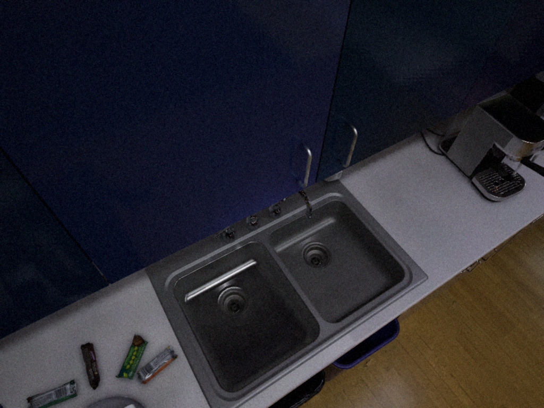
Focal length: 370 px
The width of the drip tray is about 19.1 cm.
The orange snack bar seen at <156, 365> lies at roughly 109.6 cm from the camera.
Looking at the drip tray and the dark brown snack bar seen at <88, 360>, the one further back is the drip tray.
